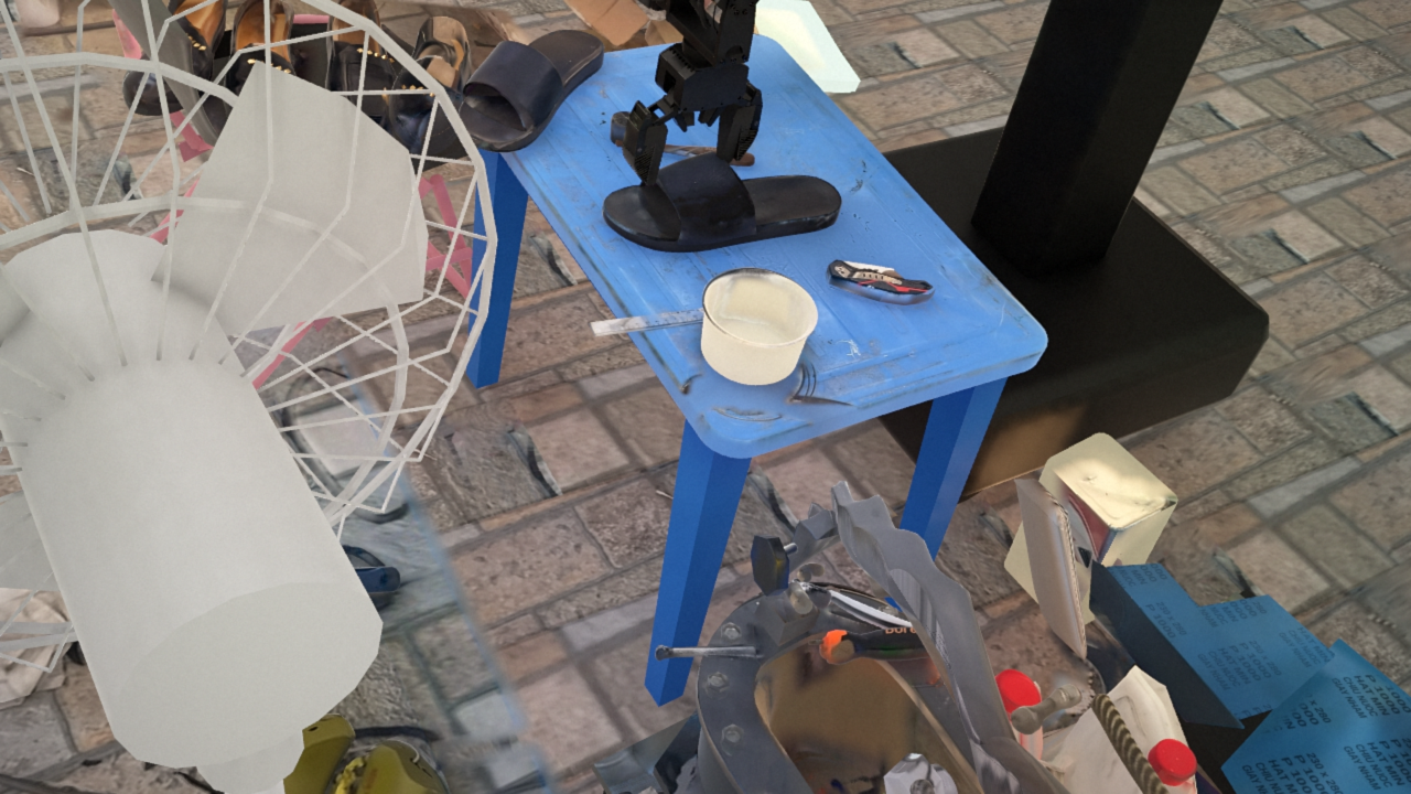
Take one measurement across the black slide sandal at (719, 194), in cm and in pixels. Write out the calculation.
Real size: about 10.8 cm
Edges: (712, 151), (728, 245)
Size in pixels = sqrt((728 - 712)^2 + (245 - 151)^2) = 95 px
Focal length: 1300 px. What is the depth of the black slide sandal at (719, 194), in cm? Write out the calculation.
Distance from the camera = focal length * real size / size in pixels = 1300 * 10.8 / 95 = 147.8 cm
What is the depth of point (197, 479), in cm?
52.9
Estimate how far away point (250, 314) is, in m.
0.665
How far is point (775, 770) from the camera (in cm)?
116.5
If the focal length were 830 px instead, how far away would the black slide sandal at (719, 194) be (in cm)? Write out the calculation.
Distance from the camera = focal length * real size / size in pixels = 830 * 10.8 / 95 = 94.4 cm
